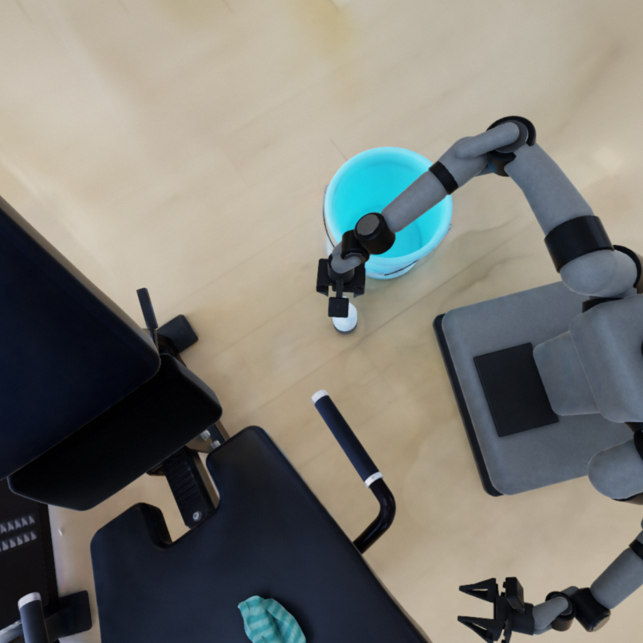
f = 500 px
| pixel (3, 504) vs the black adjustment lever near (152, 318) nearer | The black adjustment lever near (152, 318) |
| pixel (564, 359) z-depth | 103 centimeters |
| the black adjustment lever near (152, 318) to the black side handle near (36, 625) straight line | 54 centimeters |
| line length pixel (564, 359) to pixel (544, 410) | 22 centimeters |
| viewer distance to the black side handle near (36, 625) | 85 centimeters |
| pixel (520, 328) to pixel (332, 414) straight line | 62 centimeters |
